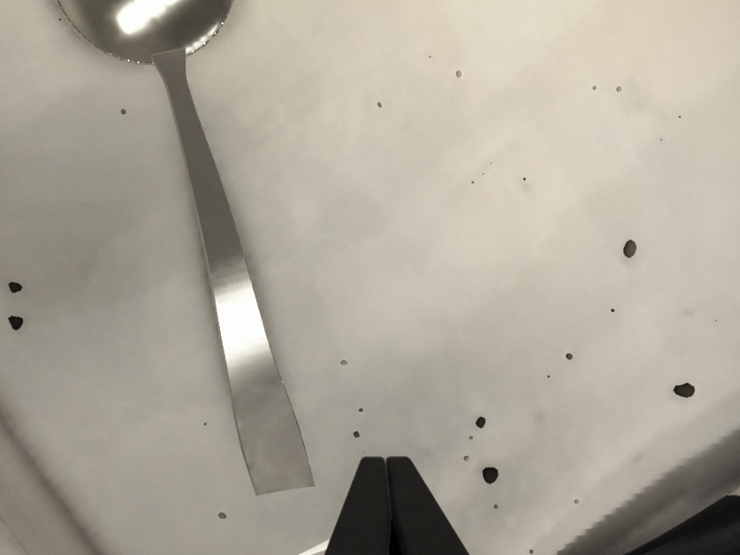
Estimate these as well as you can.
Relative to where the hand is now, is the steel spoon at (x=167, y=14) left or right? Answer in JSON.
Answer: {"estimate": "left"}
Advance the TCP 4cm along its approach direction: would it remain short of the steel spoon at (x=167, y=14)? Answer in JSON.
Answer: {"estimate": true}
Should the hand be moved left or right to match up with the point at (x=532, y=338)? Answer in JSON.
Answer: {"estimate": "right"}
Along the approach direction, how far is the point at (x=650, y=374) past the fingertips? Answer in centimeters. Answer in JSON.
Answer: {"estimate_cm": 6.6}
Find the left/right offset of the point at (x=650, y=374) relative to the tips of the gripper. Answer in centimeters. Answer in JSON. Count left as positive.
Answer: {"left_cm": -8.1}
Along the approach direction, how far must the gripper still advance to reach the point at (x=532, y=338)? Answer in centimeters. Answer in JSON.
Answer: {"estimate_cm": 6.5}
